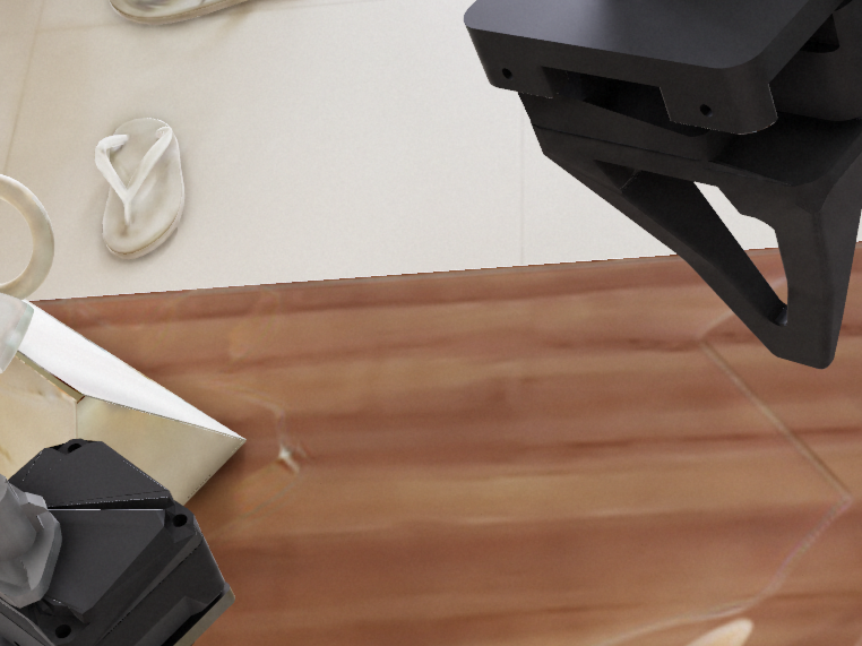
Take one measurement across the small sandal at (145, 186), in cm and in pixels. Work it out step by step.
Real size ≈ 8.3 cm
Endpoints: (108, 191), (183, 183)
Apparent size = √((183 − 108)² + (191 − 183)²) = 75 px
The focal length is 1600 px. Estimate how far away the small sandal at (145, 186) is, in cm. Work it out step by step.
Depth = focal length × real size / apparent size = 1600 × 8.3 / 75 = 177.1 cm
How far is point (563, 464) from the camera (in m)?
0.482
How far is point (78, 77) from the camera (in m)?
1.886
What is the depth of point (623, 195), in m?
0.317
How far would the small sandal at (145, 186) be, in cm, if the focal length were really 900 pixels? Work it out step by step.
Depth = focal length × real size / apparent size = 900 × 8.3 / 75 = 99.6 cm
